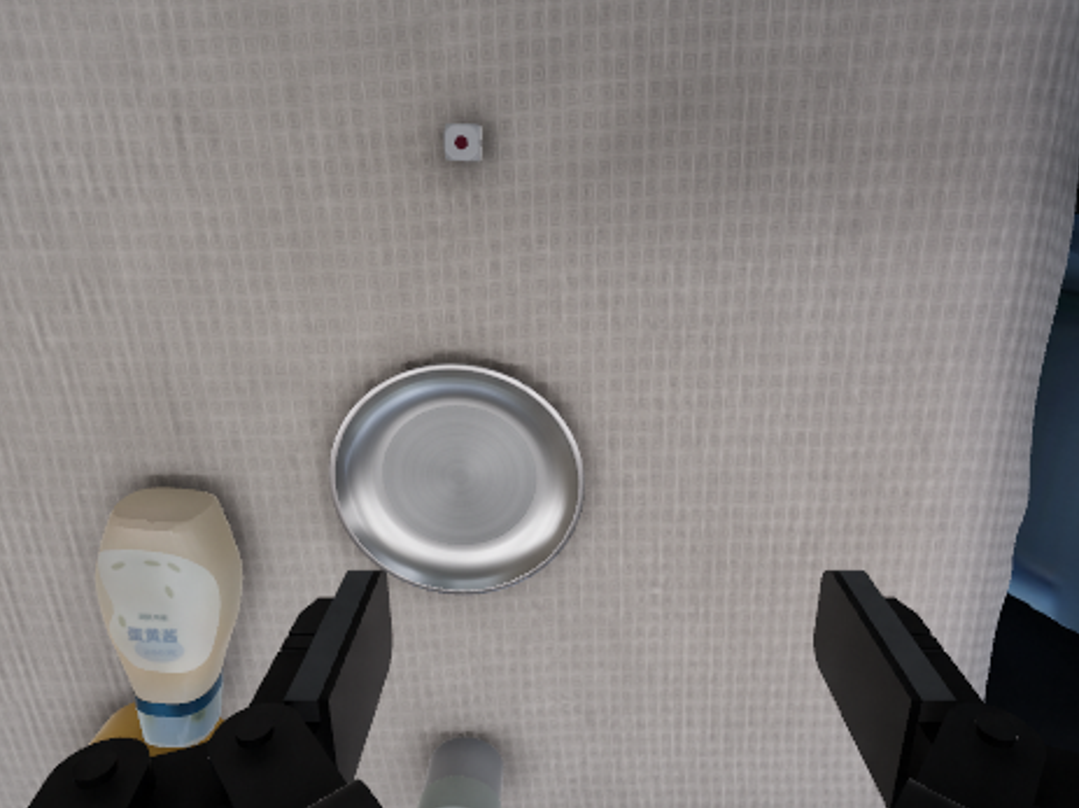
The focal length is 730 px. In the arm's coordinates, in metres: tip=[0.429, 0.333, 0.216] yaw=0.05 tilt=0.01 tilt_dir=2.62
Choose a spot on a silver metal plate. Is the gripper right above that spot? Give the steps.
Silver metal plate: pixel (504, 476)
Going straight down, the gripper lands at: (581, 320)
Gap right in the image ≈ -0.043 m
Gap up in the image ≈ -0.089 m
Image right, in the arm's axes = (cos(yaw), sin(yaw)) = (cos(0.05), sin(0.05)) = (0.999, 0.050)
Image up, in the arm's axes = (-sin(yaw), cos(yaw)) = (-0.050, 0.999)
Move = gap right × image right + gap up × image up = -0.043 × (0.999, 0.050) + (-0.089) × (-0.050, 0.999) = (-0.039, -0.091) m
Target = tip + move = (0.429, 0.333) + (-0.039, -0.091) = (0.390, 0.242) m
Length of the move = √((-0.039)² + (-0.091)²) = 0.099 m
Lined up (within 0.02 m)? 0.099 ≥ 0.02, so no
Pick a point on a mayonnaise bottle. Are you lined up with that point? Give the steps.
Mayonnaise bottle: pixel (166, 641)
Going straight down, the gripper lands at: (581, 320)
Gap right in the image ≈ -0.223 m
Gap up in the image ≈ -0.167 m
Image right, in the arm's axes = (cos(yaw), sin(yaw)) = (cos(0.05), sin(0.05)) = (0.999, 0.050)
Image up, in the arm's axes = (-sin(yaw), cos(yaw)) = (-0.050, 0.999)
Move = gap right × image right + gap up × image up = -0.223 × (0.999, 0.050) + (-0.167) × (-0.050, 0.999) = (-0.214, -0.178) m
Target = tip + move = (0.429, 0.333) + (-0.214, -0.178) = (0.215, 0.155) m
Length of the move = √((-0.214)² + (-0.178)²) = 0.278 m
Lined up (within 0.02 m)? 0.278 ≥ 0.02, so no
